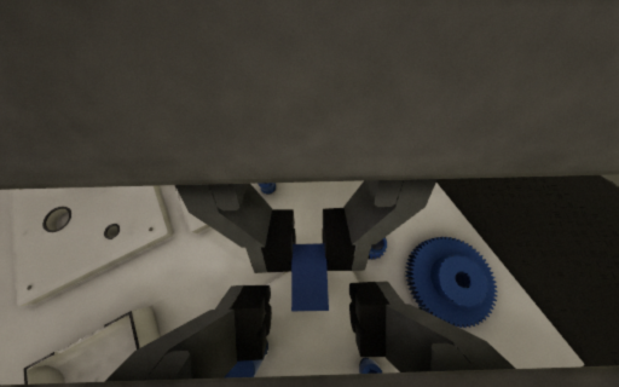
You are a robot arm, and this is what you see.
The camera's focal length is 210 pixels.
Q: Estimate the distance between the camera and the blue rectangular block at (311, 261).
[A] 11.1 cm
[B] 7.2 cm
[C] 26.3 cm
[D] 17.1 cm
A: B
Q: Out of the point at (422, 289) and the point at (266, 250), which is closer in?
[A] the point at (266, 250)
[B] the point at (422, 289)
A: A
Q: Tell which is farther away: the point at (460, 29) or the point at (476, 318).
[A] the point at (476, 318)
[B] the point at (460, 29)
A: A
